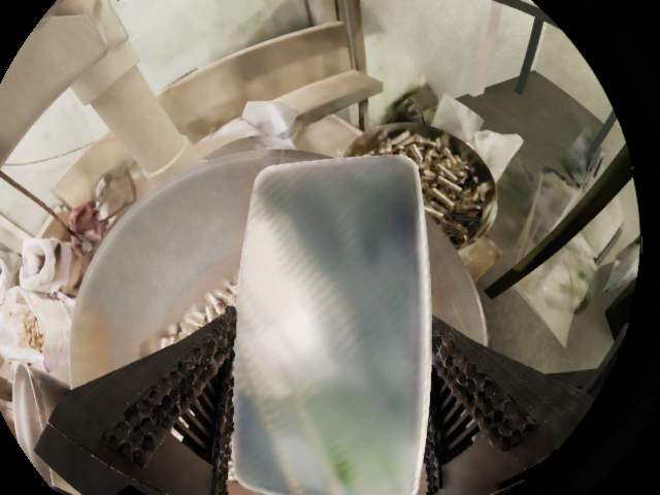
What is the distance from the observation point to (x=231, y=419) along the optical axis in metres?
0.074

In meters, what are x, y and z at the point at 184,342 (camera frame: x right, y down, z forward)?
(-0.042, 0.027, 0.061)

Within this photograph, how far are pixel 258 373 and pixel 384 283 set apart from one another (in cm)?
5.5

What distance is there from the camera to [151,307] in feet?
0.801

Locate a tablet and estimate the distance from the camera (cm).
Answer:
(360, 354), 7.7 cm

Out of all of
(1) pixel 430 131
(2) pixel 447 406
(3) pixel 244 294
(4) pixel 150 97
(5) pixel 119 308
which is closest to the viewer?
(2) pixel 447 406

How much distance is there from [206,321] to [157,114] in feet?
0.747

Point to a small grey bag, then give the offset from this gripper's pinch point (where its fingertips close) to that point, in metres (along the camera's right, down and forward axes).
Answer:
(277, 117), offset (-0.081, -0.236, 0.259)

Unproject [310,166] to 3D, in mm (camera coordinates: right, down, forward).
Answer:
(-8, -34, 104)

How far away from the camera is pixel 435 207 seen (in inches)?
10.39

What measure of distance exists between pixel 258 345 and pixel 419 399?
0.191 feet

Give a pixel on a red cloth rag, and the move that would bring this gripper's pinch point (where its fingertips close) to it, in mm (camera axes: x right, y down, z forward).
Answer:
(91, 229), offset (-458, -65, 235)

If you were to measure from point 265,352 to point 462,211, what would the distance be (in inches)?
10.27

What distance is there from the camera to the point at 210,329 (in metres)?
0.073

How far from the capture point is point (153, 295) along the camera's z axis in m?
0.248

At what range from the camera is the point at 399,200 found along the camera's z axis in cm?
9.1

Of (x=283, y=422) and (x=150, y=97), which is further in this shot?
(x=150, y=97)

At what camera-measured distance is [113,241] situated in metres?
0.205

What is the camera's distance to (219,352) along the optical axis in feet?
0.240

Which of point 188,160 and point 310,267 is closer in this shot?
point 310,267
